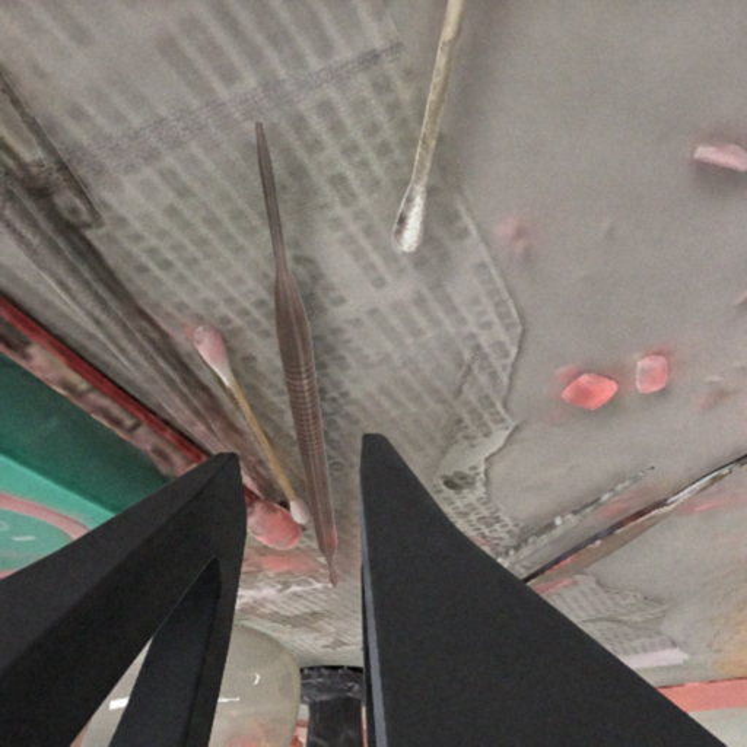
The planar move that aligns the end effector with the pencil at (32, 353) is 5 cm to the left and 1 cm up.
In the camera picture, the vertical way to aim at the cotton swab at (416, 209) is up.
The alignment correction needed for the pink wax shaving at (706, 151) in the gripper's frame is 6 cm to the right and 4 cm up.
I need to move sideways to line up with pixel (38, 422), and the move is 6 cm to the left.
